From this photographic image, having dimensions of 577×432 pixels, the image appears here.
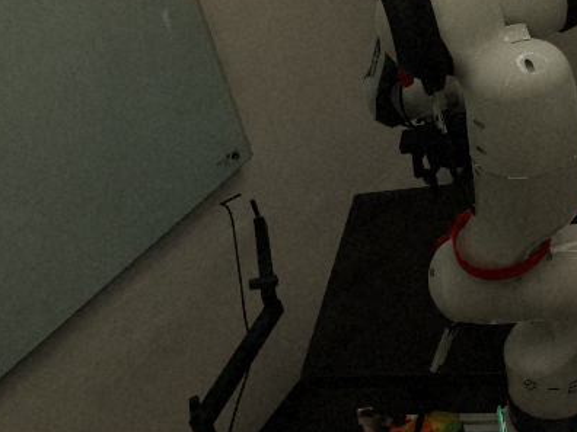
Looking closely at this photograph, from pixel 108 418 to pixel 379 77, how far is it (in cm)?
112.8

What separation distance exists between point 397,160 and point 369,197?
0.925m

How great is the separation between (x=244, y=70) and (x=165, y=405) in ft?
2.955

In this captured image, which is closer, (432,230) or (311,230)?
(432,230)

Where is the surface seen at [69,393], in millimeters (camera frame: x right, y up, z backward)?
(-489, -397, -1623)

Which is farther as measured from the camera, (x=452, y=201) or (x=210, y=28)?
(x=210, y=28)

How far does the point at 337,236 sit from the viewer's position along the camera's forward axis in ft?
7.844

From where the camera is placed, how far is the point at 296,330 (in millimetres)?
2280

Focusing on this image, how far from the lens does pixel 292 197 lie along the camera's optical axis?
2.168 metres

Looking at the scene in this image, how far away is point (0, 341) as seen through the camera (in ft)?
4.664

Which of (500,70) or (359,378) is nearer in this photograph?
(500,70)

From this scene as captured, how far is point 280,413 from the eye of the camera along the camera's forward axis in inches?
89.19

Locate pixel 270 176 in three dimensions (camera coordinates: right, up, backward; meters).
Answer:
(-0.052, 0.113, -2.074)

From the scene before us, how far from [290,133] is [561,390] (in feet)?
4.512

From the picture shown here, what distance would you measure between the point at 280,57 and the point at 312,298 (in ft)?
2.555

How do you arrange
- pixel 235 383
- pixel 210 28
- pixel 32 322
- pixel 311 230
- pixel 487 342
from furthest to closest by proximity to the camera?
pixel 311 230 > pixel 210 28 > pixel 32 322 > pixel 487 342 > pixel 235 383

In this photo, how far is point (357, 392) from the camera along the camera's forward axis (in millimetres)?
2357

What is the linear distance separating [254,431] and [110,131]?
107.4 centimetres

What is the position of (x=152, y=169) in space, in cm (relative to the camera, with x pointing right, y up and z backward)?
(-31.2, 10.7, -166.4)

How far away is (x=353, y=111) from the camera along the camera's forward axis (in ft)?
7.759

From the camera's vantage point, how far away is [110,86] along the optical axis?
60.75 inches

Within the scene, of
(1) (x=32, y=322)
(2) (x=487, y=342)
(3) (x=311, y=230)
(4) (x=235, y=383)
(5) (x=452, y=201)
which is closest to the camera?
(4) (x=235, y=383)

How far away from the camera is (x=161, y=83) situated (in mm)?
1651
